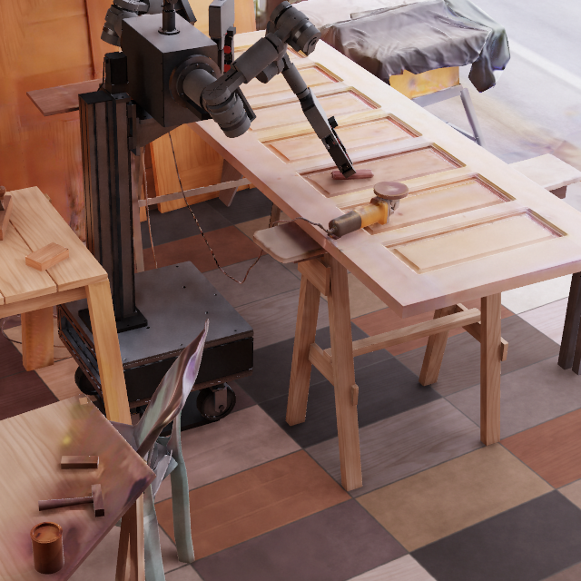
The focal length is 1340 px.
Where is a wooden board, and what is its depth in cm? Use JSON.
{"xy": [283, 239], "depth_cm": 406.6}
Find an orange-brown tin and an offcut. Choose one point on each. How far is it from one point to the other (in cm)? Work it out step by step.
Orange-brown tin: pixel (42, 555), depth ≈ 299.8 cm
Offcut: pixel (45, 259), depth ≈ 412.8 cm
Gap in the image plane ≈ 71.6 cm
Depth gap = 412.8 − 299.8 = 113.0 cm
Distance = √(gap in the image plane² + depth gap²) = √(71.6² + 113.0²) = 133.8 cm
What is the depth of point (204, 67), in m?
3.992
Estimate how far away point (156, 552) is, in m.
3.765
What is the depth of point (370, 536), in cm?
425.1
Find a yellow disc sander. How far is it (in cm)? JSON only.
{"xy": [373, 211], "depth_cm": 404.3}
